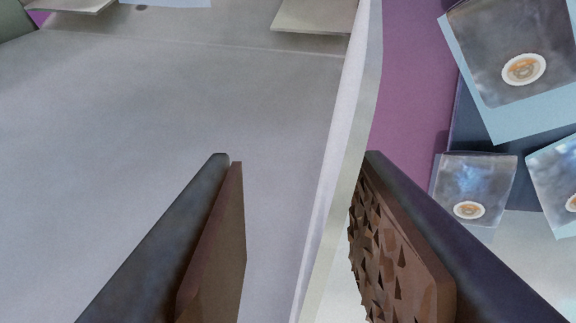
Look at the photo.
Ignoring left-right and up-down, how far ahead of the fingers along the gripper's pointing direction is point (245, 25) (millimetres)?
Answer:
To be level with point (245, 25), the gripper must still advance 306 millimetres.
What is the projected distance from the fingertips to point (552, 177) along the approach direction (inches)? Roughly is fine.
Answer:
Moving straight along its axis, the tool tip reaches the level of point (552, 177) after 13 inches.
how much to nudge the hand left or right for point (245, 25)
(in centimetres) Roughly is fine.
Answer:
The horizontal offset in the image from the tool tip to point (245, 25) is 4 centimetres left.
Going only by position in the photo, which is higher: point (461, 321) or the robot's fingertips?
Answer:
In the photo, the robot's fingertips appear higher than point (461, 321).
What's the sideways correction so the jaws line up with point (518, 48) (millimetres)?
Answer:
Relative to the jaws, the side-to-side position of point (518, 48) is 203 millimetres right.
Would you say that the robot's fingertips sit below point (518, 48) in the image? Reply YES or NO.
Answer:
YES.
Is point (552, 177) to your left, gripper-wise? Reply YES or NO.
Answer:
NO
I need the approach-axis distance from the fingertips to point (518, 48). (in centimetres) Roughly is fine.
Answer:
Projected onto the approach axis, the distance from the fingertips to point (518, 48) comes to 28 centimetres.
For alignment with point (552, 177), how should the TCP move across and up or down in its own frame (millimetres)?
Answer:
Aligning the claw with point (552, 177) in the gripper's own frame takes 290 millimetres right and 103 millimetres down.
